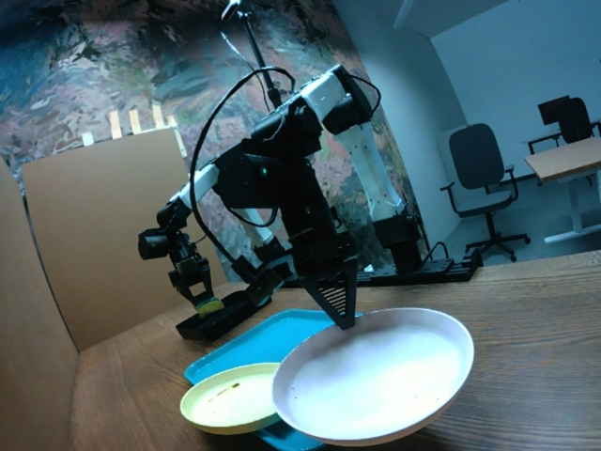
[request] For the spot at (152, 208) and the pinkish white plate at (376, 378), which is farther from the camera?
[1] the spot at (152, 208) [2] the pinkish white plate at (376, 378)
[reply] 1
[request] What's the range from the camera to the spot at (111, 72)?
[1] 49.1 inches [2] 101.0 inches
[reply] 1
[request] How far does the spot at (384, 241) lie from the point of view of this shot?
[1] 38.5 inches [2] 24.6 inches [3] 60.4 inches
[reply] 2
